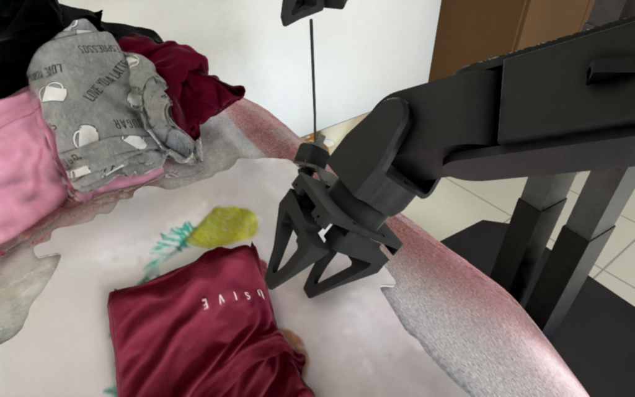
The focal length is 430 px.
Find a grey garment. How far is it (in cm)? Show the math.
Location: (116, 122)
Edges: (73, 19), (142, 175)
Span in the image = √((142 − 73)² + (175 − 19)²) = 171 px
Actual span ≈ 22.8 cm
Depth = focal length × actual span / span in the image = 430 × 22.8 / 171 = 57.3 cm
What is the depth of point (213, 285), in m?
0.419
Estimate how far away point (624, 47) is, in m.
0.239
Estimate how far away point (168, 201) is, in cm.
58.0
